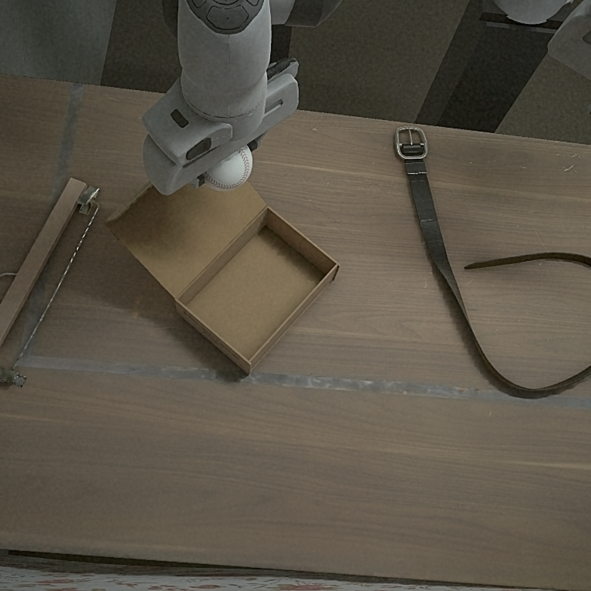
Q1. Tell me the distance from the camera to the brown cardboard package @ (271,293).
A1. 109.1 cm.

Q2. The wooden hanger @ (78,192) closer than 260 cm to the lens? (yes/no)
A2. Yes.

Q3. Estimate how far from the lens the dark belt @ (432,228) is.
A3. 114.8 cm.

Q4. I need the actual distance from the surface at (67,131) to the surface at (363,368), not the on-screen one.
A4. 61.8 cm.

